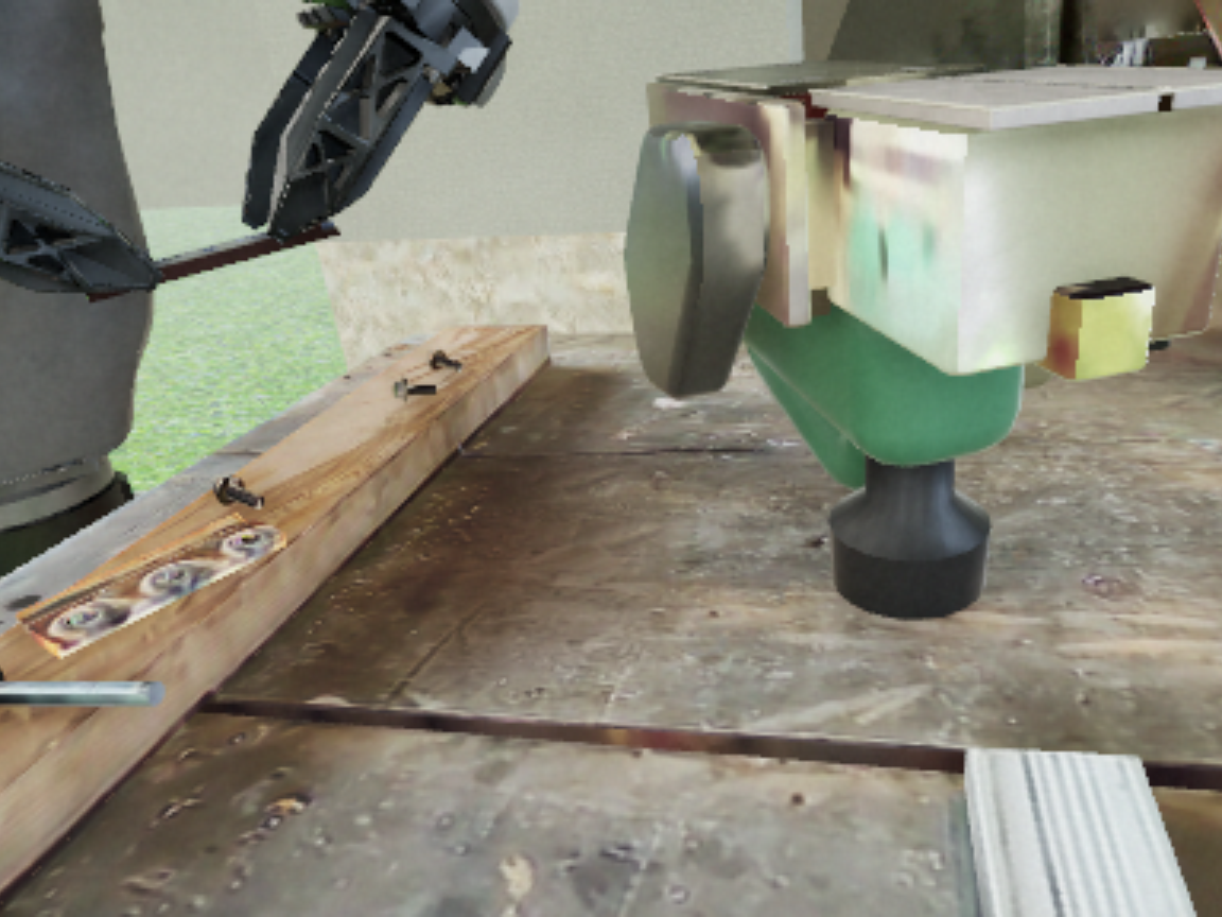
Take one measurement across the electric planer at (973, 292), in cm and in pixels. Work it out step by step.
Real span ≈ 15.5 cm
Edges: (968, 604), (978, 64)
Apparent span = √((978 − 968)² + (604 − 64)²) = 540 px
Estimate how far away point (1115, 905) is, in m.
0.187
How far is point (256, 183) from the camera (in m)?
0.322
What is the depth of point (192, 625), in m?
0.280
